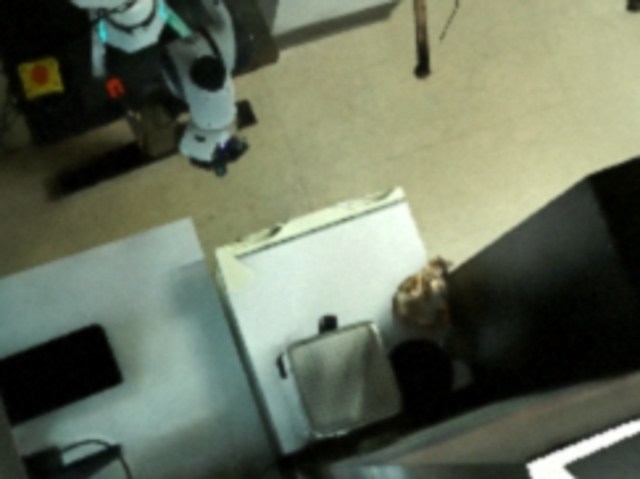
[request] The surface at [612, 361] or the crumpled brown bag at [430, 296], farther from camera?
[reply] The crumpled brown bag at [430, 296] is further away.
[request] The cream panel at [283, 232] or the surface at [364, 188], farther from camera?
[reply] The surface at [364, 188] is further away.
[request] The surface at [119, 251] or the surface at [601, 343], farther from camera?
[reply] The surface at [119, 251] is further away.
